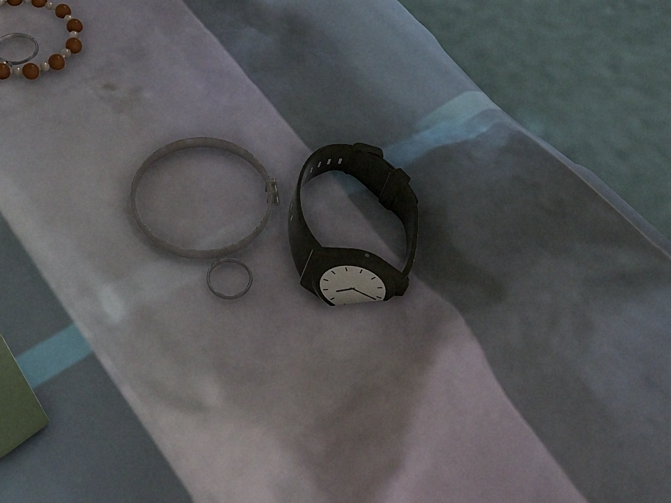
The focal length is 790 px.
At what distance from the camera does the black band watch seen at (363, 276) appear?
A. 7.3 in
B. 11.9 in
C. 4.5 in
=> B
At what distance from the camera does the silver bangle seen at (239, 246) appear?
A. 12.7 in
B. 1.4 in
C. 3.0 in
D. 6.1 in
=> A
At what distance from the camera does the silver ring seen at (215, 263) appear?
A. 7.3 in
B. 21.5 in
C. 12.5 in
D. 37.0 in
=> C
